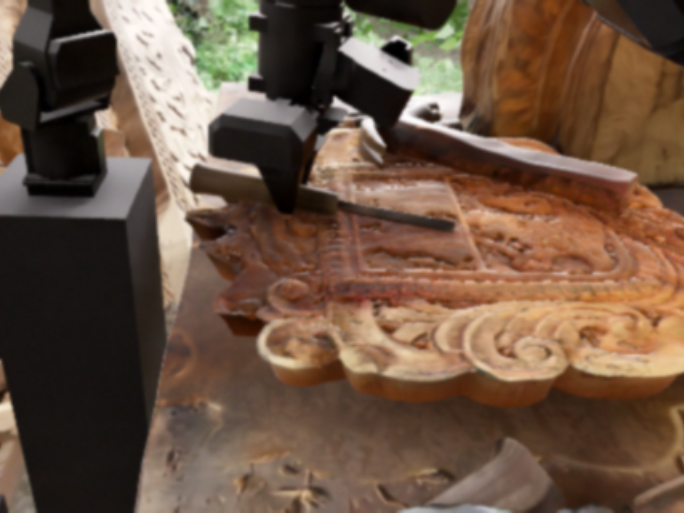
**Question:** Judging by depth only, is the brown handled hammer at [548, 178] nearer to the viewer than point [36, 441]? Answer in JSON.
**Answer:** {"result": true}

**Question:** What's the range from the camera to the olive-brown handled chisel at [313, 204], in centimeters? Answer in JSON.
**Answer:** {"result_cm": 55}

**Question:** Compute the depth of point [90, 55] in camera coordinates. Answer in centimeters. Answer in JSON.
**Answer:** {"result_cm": 64}

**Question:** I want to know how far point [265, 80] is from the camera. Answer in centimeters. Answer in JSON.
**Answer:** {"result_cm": 49}

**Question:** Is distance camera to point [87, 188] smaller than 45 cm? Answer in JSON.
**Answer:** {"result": false}

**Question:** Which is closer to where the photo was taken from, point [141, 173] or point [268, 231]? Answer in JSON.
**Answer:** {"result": "point [268, 231]"}

